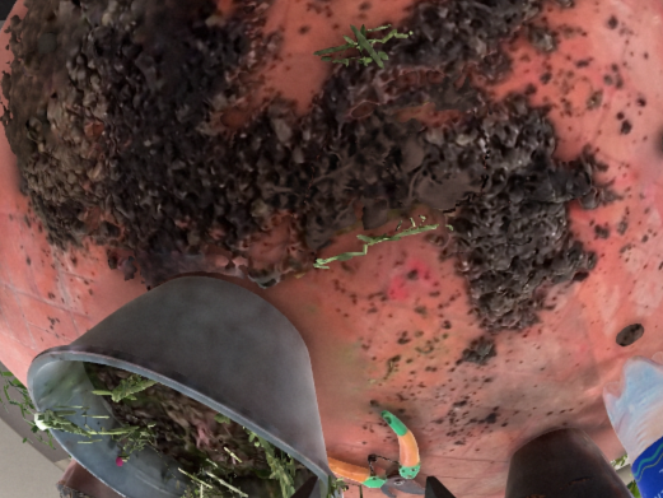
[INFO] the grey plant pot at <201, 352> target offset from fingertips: left 8.2 cm, up 3.8 cm, forward 4.3 cm
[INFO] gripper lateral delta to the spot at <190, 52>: left 9.7 cm
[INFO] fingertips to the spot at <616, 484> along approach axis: 10.1 cm
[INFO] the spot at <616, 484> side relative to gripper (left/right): right
